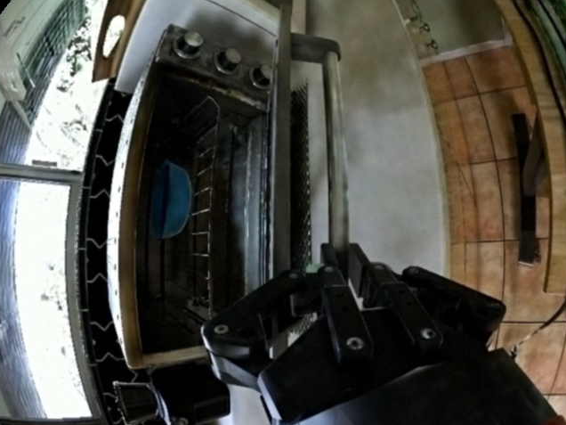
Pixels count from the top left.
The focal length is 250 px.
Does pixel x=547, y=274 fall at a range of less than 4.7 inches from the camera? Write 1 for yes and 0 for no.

0

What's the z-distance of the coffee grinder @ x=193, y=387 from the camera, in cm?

around 46.6 centimeters

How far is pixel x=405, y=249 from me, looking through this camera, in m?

around 0.256 meters

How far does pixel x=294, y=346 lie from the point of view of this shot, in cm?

around 7.4 centimeters

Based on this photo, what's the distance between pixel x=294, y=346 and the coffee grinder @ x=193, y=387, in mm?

around 582 millimeters

